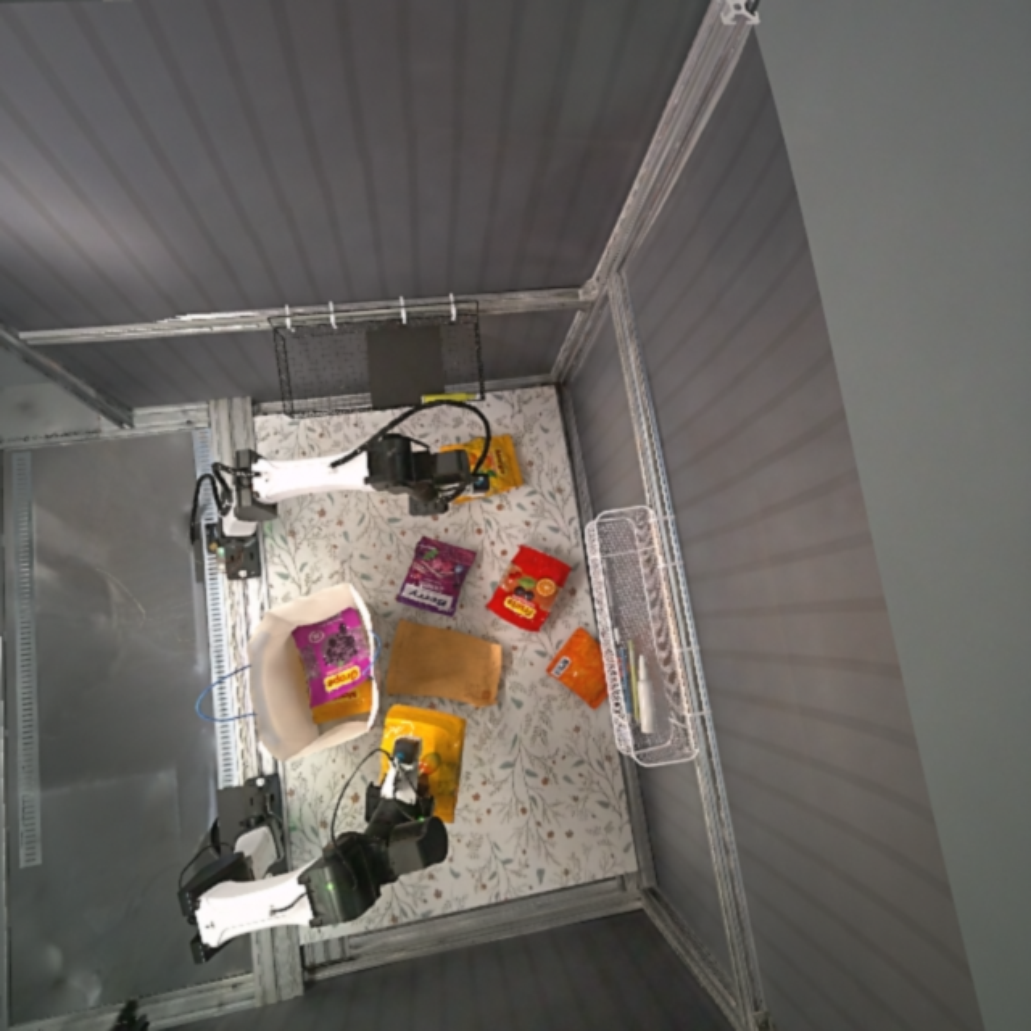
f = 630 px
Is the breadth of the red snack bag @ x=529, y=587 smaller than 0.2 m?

Yes.

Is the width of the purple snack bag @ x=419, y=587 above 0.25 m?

No.

